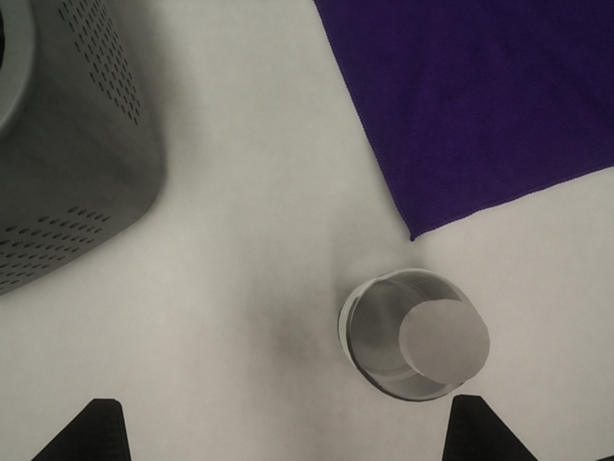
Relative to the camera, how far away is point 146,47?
368mm

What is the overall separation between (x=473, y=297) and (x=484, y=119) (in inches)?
4.90

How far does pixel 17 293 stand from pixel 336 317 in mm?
216

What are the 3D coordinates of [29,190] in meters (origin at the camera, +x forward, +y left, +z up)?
(0.207, 0.113, 0.016)

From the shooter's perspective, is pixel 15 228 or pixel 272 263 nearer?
pixel 15 228

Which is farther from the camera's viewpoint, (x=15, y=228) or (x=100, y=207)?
(x=100, y=207)

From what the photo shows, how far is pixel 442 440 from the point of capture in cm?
32.6

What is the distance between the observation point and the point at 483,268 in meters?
0.343

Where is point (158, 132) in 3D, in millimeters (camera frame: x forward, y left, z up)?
(358, 105, 69)

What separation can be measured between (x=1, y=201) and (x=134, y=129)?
4.16 inches

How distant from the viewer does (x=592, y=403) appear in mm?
330

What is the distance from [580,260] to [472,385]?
11.2cm

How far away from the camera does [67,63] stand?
20.6 cm

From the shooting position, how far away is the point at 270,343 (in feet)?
1.101

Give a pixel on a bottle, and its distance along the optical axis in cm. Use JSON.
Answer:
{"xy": [441, 332], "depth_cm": 18.2}

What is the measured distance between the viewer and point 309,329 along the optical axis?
1.106ft

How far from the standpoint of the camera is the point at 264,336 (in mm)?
336
